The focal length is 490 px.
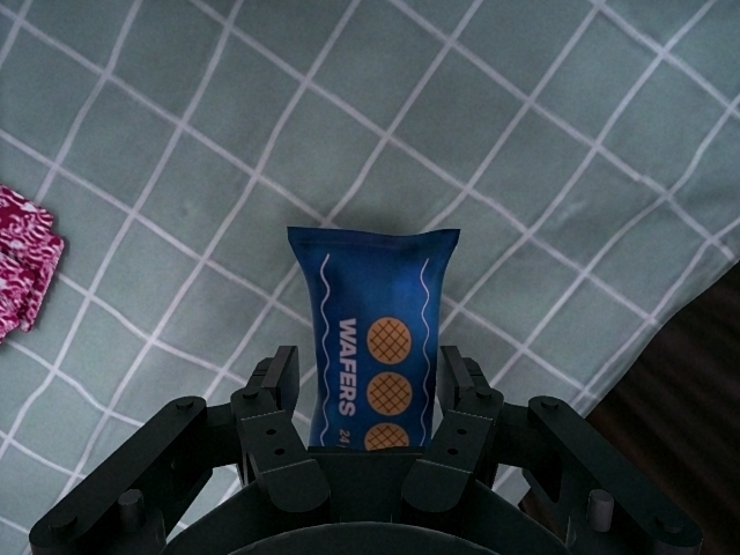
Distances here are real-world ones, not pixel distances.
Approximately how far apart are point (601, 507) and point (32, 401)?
0.895 feet

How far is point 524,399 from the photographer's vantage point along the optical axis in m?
0.26

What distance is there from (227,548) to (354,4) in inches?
7.98

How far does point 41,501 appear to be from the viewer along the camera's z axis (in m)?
0.27

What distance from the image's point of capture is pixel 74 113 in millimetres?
219

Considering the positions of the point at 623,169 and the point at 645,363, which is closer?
the point at 623,169

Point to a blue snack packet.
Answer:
(368, 406)

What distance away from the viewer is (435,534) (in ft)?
0.22

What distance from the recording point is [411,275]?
0.561 ft

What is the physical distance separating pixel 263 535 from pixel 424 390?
89 mm

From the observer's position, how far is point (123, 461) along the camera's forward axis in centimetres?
12.1

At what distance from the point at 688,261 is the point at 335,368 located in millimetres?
181

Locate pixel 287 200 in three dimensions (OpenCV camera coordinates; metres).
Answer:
(-0.038, -0.035, 0.227)

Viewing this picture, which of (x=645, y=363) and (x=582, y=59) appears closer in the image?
(x=582, y=59)

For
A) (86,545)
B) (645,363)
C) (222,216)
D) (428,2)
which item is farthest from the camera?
(645,363)

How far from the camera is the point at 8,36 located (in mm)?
211

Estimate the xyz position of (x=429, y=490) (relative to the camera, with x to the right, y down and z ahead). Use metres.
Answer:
(0.012, 0.043, 0.100)

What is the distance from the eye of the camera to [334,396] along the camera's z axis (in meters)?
0.18
